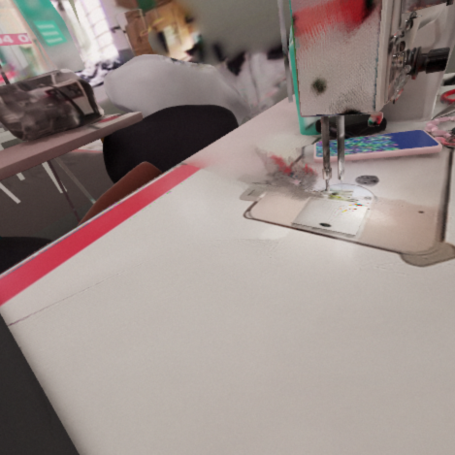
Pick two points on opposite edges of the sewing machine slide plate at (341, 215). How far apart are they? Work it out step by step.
True size ≈ 6.3 cm
Edge pixels: (300, 208), (362, 220)
Apparent size = √((362 − 300)² + (220 − 208)²) = 63 px
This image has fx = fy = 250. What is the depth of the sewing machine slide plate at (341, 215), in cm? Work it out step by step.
Distance = focal length × true size ÷ apparent size = 250 × 6.3 ÷ 63 = 25.0 cm
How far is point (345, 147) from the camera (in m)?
0.369
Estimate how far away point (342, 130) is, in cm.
24.6
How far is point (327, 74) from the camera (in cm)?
19.9
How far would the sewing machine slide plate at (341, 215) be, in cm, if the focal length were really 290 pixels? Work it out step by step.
Distance = focal length × true size ÷ apparent size = 290 × 6.3 ÷ 63 = 29.0 cm
